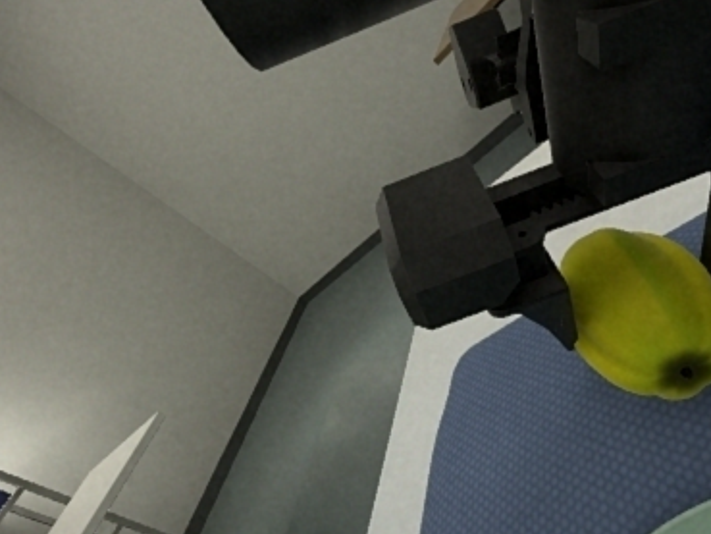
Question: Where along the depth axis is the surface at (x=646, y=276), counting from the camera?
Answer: 17.4cm.

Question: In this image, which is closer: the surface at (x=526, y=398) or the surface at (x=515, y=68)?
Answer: The surface at (x=515, y=68).

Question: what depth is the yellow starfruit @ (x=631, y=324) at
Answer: 16.7cm.

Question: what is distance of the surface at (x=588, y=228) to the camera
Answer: 44.0cm.

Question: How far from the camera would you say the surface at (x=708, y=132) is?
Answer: 12.7cm.

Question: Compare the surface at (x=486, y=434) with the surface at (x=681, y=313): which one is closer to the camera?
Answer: The surface at (x=681, y=313).

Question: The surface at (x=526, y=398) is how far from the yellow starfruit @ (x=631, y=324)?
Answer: 13.7cm.

